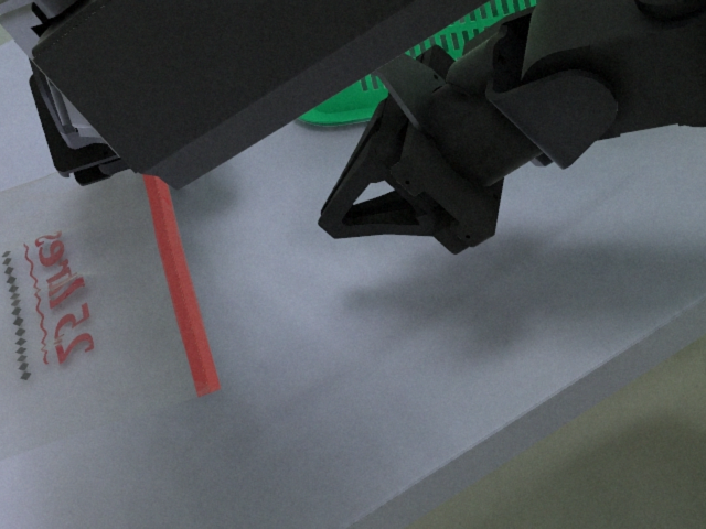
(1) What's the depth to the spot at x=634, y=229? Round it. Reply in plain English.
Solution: It's roughly 112 cm from the lens.
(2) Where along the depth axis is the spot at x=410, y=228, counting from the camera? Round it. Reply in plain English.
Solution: About 107 cm.
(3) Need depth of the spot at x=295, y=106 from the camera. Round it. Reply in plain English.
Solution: The depth is 76 cm.
